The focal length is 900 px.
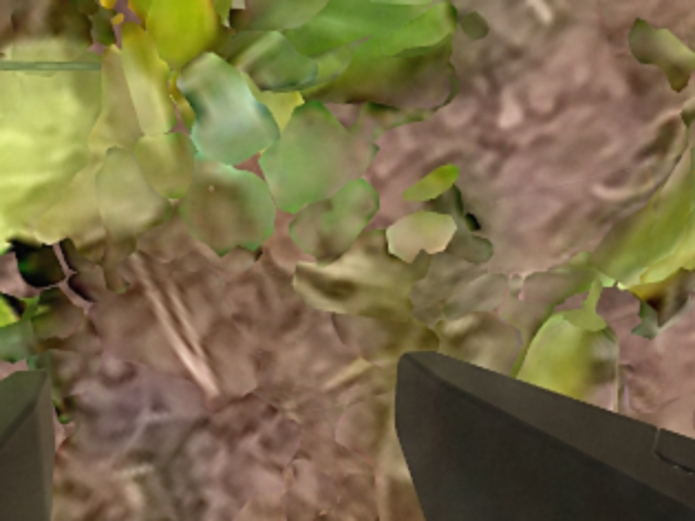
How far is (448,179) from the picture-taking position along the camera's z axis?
184 mm

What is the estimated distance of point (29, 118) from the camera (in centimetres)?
15.3

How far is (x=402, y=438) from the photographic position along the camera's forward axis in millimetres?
112

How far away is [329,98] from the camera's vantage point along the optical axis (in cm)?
17.1

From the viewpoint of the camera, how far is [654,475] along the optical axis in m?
0.07

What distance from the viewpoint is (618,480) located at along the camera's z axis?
7.2cm

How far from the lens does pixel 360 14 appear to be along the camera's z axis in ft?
0.53

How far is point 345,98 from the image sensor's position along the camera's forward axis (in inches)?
6.73

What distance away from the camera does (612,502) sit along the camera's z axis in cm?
7.3
